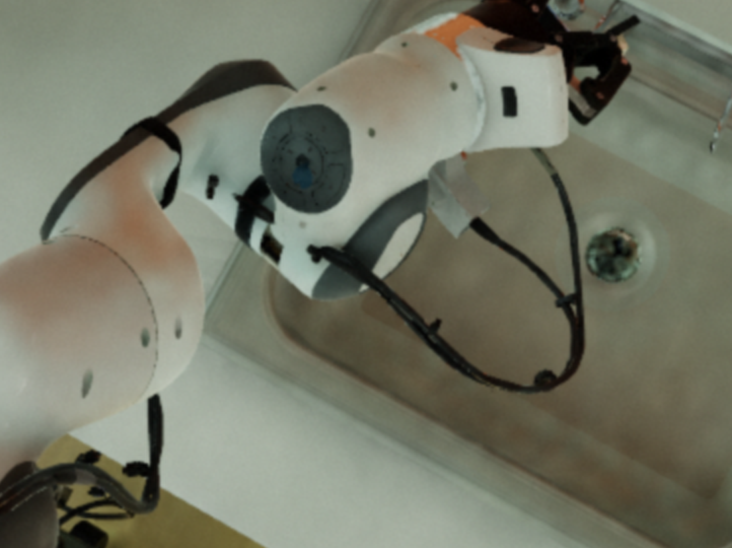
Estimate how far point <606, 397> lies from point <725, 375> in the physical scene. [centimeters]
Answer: 9 centimeters.
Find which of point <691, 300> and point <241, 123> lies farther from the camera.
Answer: Point <691, 300>.
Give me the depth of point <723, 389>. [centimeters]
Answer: 234 centimeters.
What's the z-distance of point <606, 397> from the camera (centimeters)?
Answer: 236 centimeters.
